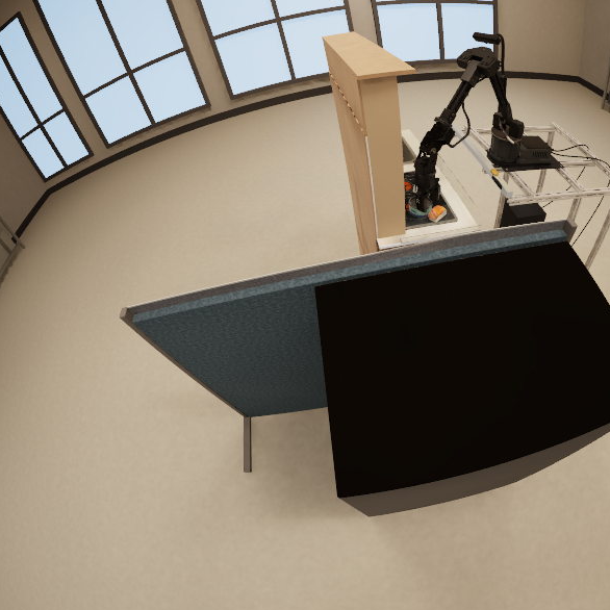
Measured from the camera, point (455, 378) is 47 cm away.
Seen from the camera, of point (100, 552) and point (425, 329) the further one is point (100, 552).
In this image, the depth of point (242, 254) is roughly 201 cm.
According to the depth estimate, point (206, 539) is 108 cm from the camera.
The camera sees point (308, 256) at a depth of 187 cm.
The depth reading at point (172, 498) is 121 cm.
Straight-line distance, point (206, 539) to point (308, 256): 147 cm.
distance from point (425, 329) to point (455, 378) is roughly 10 cm
